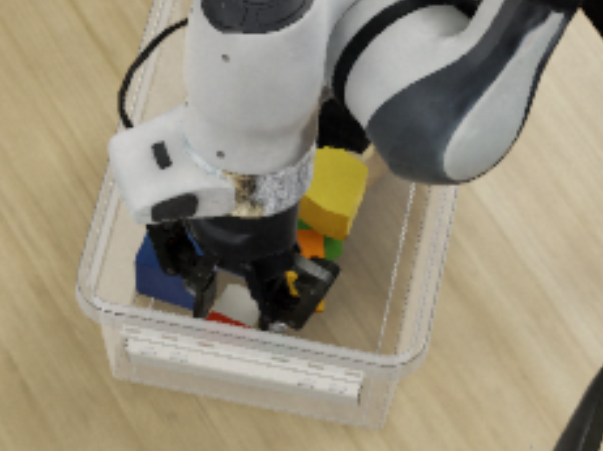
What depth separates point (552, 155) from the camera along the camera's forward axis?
1849 mm

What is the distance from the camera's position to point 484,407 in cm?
174.4

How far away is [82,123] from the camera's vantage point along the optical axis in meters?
1.849

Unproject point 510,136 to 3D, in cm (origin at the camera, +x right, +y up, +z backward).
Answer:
(12.9, 5.5, -147.9)

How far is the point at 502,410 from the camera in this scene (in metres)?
1.743

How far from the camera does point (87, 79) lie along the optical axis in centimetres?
186.9

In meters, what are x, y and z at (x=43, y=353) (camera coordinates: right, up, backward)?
(-0.188, -0.093, -1.755)

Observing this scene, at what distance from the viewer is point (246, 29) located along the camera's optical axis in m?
1.424

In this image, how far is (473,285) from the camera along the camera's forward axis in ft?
5.879

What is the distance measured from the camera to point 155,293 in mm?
1766

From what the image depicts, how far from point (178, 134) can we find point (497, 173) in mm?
374

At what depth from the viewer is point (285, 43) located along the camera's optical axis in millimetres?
1429

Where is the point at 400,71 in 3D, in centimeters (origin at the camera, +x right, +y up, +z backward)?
(6.0, 9.4, -145.6)
